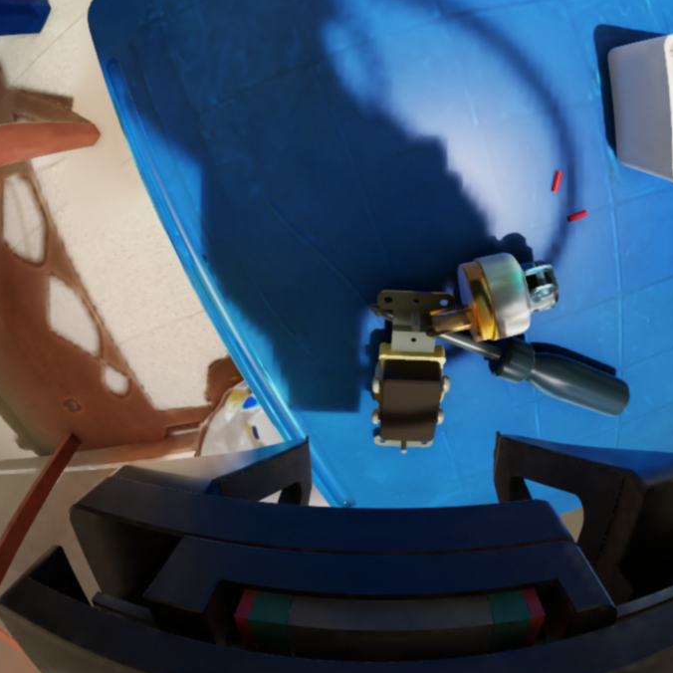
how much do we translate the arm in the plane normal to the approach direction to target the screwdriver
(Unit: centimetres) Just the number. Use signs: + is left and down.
(-9.6, -0.1)
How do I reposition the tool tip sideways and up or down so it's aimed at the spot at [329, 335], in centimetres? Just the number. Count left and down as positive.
(3.2, -2.4)
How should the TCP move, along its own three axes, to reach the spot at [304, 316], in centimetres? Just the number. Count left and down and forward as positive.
(4.4, -3.4, 7.7)
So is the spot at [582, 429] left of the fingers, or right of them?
right
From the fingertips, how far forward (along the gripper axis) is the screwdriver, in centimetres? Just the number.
6.3
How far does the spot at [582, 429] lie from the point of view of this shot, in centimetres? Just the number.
22.9
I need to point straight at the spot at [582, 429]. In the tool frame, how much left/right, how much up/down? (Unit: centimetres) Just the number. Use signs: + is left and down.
(-12.7, 4.7)
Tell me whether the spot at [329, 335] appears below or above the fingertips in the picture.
above
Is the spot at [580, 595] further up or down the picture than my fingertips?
down
